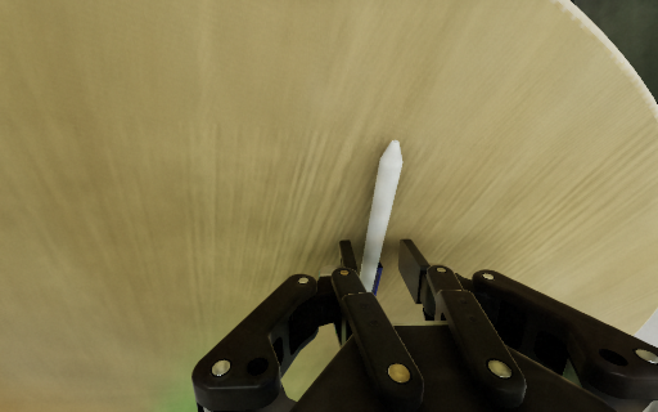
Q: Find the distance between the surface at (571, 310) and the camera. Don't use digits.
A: Ninety-five millimetres.
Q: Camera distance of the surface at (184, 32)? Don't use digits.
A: Ninety-three millimetres.
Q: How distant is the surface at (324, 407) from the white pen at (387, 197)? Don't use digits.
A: Eighty-eight millimetres.
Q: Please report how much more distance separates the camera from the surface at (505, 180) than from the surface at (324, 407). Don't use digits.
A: Seventy-three millimetres.
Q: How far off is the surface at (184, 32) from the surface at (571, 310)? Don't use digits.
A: One hundred sixty-six millimetres.
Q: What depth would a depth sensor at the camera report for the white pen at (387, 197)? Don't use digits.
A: One hundred thirty millimetres.
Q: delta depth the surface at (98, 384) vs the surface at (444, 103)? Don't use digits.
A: Two hundred twenty-two millimetres.
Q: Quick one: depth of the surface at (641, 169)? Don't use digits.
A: One hundred thirty-six millimetres.
